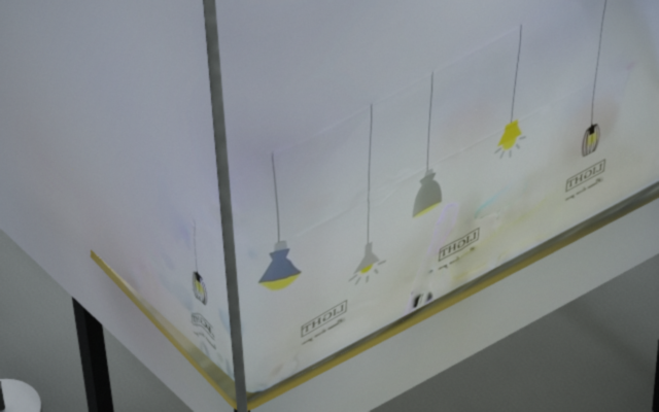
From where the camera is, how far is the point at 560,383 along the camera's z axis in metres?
5.18

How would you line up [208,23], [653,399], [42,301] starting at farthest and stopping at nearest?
1. [42,301]
2. [653,399]
3. [208,23]

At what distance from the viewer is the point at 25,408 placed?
515.5cm

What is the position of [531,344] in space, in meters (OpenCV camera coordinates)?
(0.453, 0.310, 5.269)

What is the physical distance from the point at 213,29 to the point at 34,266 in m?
2.18

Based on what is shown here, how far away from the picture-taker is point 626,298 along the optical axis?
536.8 centimetres

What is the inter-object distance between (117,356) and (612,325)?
1115 mm

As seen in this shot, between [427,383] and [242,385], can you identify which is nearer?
[242,385]

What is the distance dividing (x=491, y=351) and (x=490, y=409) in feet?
0.57

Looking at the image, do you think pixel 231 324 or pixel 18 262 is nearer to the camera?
pixel 231 324

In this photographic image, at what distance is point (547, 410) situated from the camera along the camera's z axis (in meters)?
5.12

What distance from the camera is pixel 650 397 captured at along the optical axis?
5.14m

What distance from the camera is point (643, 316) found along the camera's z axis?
532.3cm

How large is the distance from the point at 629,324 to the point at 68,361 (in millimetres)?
1266

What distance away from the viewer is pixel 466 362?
523.5 centimetres

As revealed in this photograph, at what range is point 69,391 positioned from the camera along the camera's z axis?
204.89 inches

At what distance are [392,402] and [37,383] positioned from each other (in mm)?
792

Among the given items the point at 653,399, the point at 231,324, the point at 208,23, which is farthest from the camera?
the point at 653,399

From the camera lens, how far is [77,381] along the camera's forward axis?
5.23 m

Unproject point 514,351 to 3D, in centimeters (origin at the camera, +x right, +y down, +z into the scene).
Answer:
(41.3, 32.6, 525.4)

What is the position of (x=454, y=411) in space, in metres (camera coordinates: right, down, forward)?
(0.273, 0.448, 5.127)

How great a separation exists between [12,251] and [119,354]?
0.44 metres
